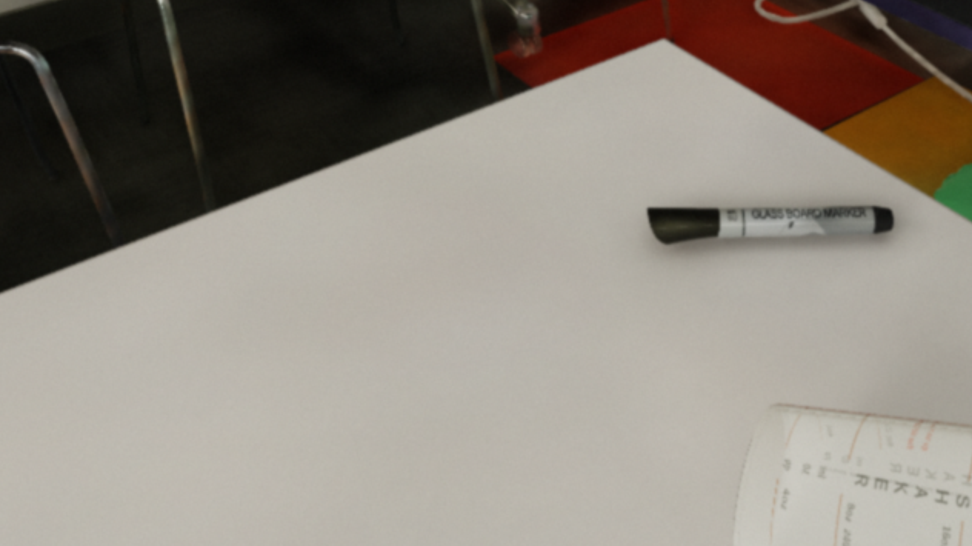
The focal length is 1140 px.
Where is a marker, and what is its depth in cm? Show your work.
Location: (771, 220)
Edges: (719, 223), (893, 219)
Apparent size = √((893 − 719)² + (223 − 219)²) = 174 px
Physical size ≈ 9.6 cm
Distance = focal length × physical size / apparent size = 1140 × 9.6 / 174 = 62.9 cm
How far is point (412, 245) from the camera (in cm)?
64.3
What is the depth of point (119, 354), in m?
0.576
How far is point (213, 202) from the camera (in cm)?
174.2
